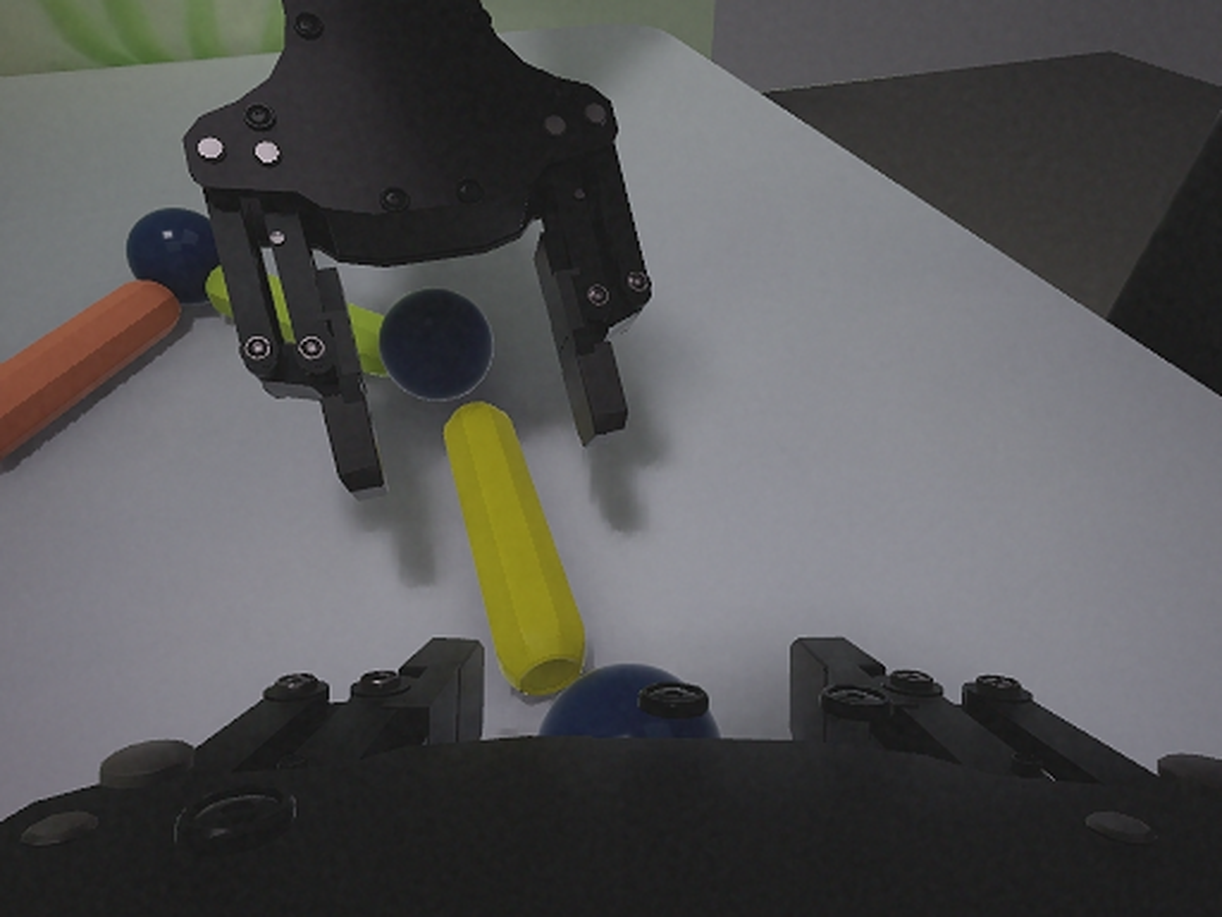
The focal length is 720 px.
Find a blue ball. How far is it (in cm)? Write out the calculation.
Location: (435, 354)
Opposite edges: (380, 343), (494, 343)
Apparent size = 494 - 380 = 114 px
Real size ~ 3.2 cm
Distance from the camera = focal length * real size / apparent size = 720 * 3.2 / 114 = 20.2 cm
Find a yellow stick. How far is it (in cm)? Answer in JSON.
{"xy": [557, 655], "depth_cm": 14.2}
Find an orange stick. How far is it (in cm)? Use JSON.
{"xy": [125, 330], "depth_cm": 23.0}
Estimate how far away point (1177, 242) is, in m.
0.26
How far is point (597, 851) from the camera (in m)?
0.04
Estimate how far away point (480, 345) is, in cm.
20.9
